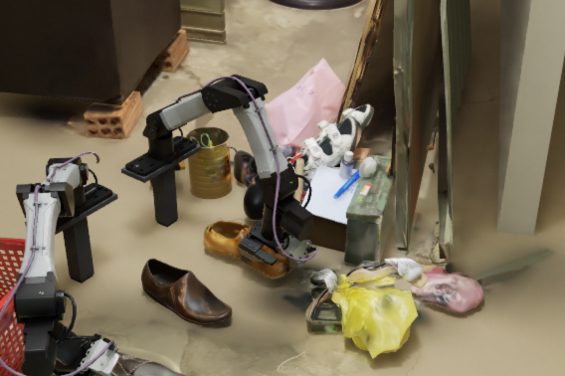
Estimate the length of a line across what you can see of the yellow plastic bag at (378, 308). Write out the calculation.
Actual span ≈ 17.4 cm
Edges: (342, 321), (412, 297)
Apparent span = √((412 - 342)² + (321 - 297)²) = 74 px
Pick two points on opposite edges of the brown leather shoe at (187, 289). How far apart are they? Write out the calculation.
Actual span ≈ 9.9 cm
Edges: (173, 312), (196, 276)
Apparent span = √((196 - 173)² + (312 - 276)²) = 43 px
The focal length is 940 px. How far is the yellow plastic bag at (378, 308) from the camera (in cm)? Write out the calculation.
Depth = focal length × actual span / apparent span = 940 × 17.4 / 74 = 221.0 cm
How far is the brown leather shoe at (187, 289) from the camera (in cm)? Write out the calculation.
Depth = focal length × actual span / apparent span = 940 × 9.9 / 43 = 216.4 cm
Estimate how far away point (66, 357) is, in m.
1.784
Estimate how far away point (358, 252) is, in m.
2.398
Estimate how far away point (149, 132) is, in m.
2.372
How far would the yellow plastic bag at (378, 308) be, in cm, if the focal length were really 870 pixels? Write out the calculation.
Depth = focal length × actual span / apparent span = 870 × 17.4 / 74 = 204.6 cm
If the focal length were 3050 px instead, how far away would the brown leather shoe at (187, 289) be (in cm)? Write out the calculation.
Depth = focal length × actual span / apparent span = 3050 × 9.9 / 43 = 702.2 cm
